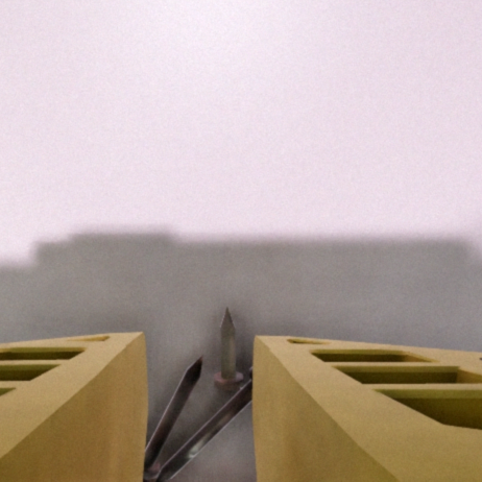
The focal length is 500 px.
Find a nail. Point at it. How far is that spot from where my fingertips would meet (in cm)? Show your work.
Where the fingertips would meet: at (199, 381), depth: about 8.0 cm
Nail: at (225, 379), depth: about 9.5 cm
Ahead = object depth - fingertip depth = 9.5 - 8.0 = 1.5 cm
Right of the fingertips: about 0.5 cm
Down from the fingertips: about 0.4 cm
Total distance = sqrt(ahead^2 + right^2 + down^2) = sqrt(1.5^2 + 0.5^2 + 0.4^2) = 1.6 cm
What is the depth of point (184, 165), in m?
0.09
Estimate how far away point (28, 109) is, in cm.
8.7
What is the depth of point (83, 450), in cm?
3.4
